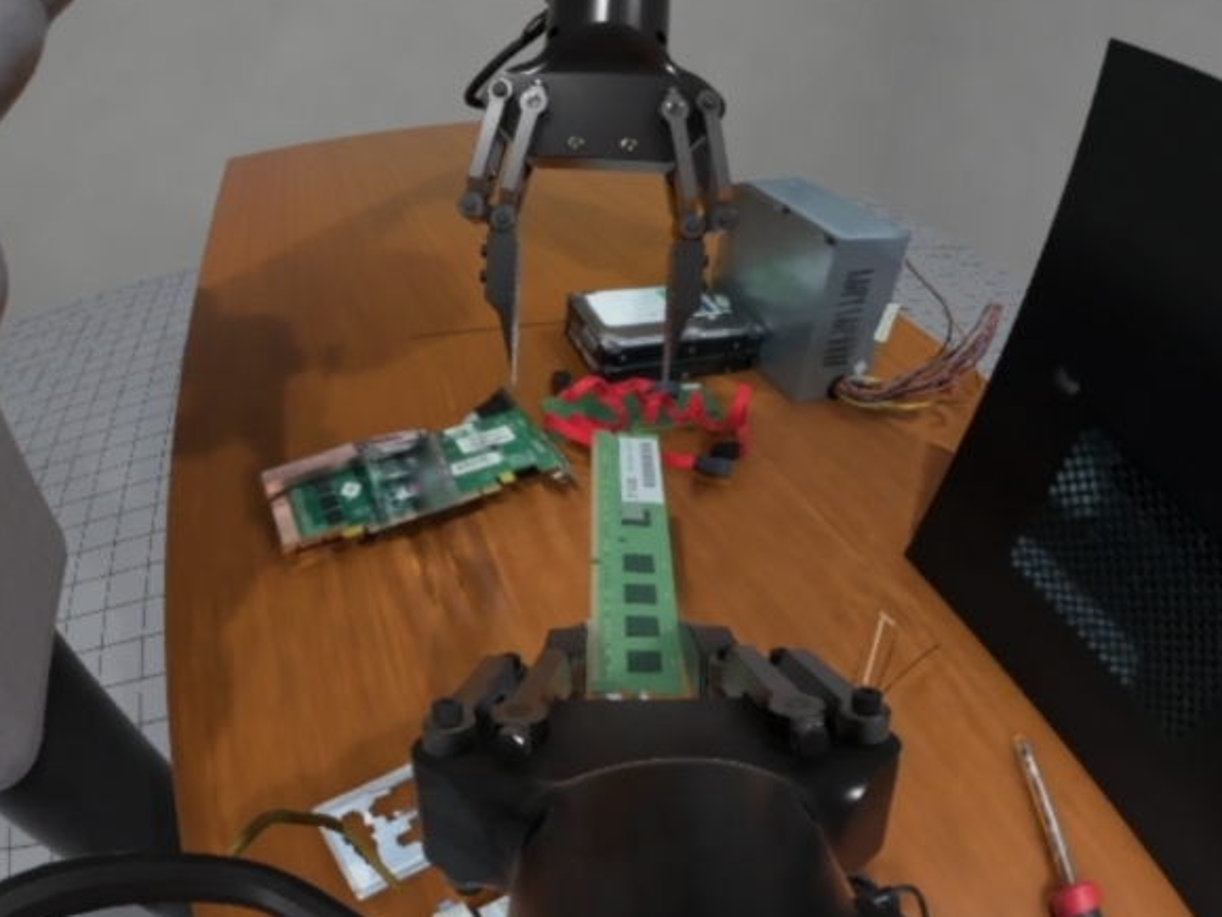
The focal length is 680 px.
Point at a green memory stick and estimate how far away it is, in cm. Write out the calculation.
Location: (633, 502)
Edge pixels: (590, 562), (671, 562)
Size in pixels = 671 - 590 = 81 px
Actual size ≈ 3.0 cm
Depth = focal length · actual size / size in pixels = 680 · 3.0 / 81 = 25.2 cm
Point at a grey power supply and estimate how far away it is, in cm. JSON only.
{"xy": [799, 285], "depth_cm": 51.4}
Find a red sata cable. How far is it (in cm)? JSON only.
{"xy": [649, 414], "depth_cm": 49.1}
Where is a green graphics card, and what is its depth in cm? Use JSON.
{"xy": [327, 515], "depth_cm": 38.7}
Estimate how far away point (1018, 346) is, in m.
0.311
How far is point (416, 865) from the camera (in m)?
0.261
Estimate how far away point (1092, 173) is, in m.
0.240
